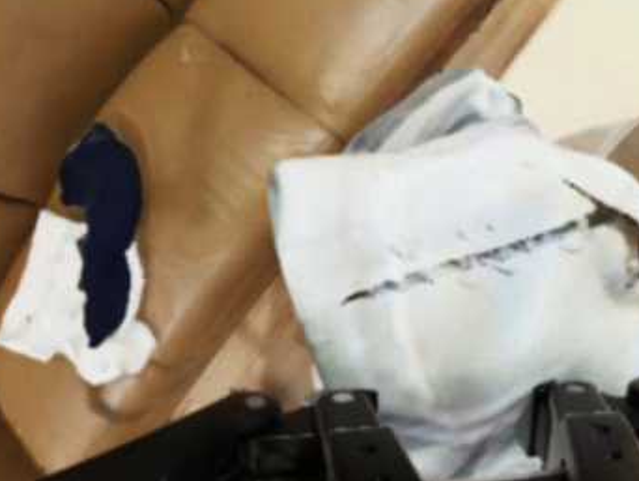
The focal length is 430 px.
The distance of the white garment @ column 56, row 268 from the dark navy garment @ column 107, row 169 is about 0.272 m.
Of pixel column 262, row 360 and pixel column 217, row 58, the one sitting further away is pixel column 262, row 360.
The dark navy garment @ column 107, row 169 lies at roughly 0.774 m from the camera.
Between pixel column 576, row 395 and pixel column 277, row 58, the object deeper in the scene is pixel column 277, row 58.
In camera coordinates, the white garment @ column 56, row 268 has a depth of 0.847 m.
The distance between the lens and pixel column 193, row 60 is 0.841 m.
